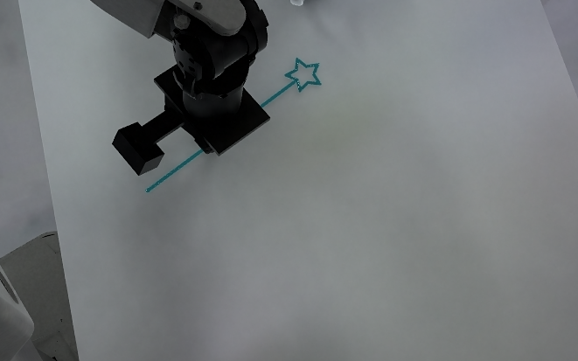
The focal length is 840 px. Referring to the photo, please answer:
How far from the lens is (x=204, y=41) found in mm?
678

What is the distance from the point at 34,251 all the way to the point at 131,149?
0.68 m

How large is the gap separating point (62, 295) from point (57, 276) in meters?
0.03

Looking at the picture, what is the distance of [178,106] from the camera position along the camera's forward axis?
816 mm

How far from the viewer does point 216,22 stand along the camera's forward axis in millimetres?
667

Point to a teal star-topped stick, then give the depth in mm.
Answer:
(314, 83), 946 mm

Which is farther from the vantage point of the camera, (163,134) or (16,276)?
(16,276)

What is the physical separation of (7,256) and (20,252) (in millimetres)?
22

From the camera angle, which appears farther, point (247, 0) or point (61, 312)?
point (61, 312)

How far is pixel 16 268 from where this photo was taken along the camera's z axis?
1375 millimetres

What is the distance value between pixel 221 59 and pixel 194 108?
11.5 centimetres

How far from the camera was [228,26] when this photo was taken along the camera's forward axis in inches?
26.34

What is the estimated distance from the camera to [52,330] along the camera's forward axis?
1.35 meters

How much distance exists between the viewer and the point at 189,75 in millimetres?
716

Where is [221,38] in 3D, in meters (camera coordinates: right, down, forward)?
(-0.055, -0.116, 0.684)

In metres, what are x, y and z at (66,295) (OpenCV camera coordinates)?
(-0.362, 0.188, 1.366)

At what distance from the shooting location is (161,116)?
0.79m

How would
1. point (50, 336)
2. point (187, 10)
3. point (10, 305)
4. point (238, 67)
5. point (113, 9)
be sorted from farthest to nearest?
point (50, 336), point (238, 67), point (113, 9), point (187, 10), point (10, 305)
